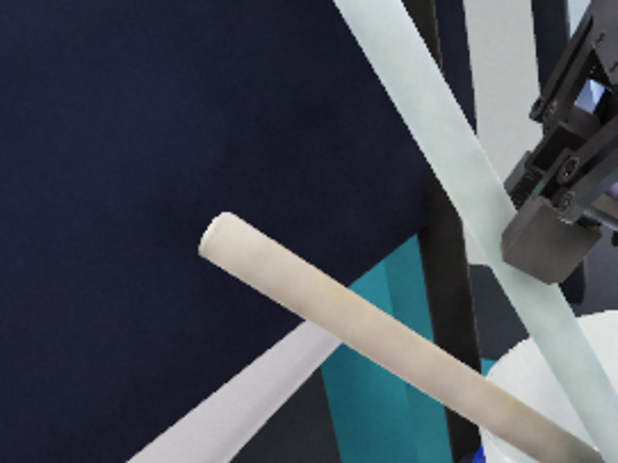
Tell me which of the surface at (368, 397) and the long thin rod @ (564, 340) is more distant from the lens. The surface at (368, 397).
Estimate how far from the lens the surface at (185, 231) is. 12.6 inches.
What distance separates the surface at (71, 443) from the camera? 11.7 inches.
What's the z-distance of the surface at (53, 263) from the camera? 11.2 inches.
